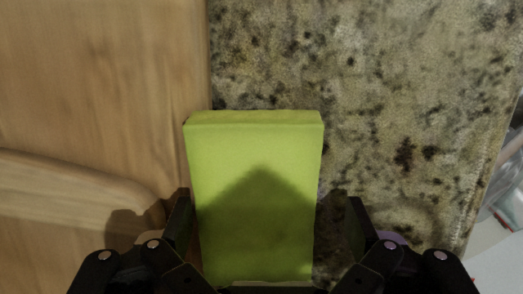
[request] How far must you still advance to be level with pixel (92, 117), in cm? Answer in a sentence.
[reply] For the fingertips to be even with pixel (92, 117), the arm must advance 1.3cm.
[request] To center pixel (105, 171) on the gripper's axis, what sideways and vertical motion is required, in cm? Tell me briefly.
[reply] Move the gripper 10.2cm left and 1.1cm up.
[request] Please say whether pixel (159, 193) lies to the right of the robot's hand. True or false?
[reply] false
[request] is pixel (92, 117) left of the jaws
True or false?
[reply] true
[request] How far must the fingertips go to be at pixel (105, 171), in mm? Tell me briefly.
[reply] Pixel (105, 171) is located 103mm from the end effector's fingertips.
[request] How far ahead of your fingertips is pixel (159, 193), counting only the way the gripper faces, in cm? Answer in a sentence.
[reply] Moving straight along its axis, the tool tip reaches the level of pixel (159, 193) after 0.6cm.
